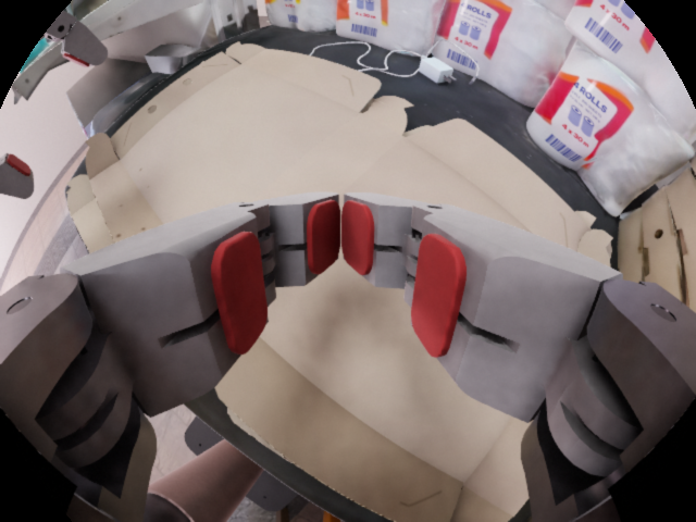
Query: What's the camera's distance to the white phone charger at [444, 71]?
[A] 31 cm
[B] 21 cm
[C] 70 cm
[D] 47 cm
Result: A
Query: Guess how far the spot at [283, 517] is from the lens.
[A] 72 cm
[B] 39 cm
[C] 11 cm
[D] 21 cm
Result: A
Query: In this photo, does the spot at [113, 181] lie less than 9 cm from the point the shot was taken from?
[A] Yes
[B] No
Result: B
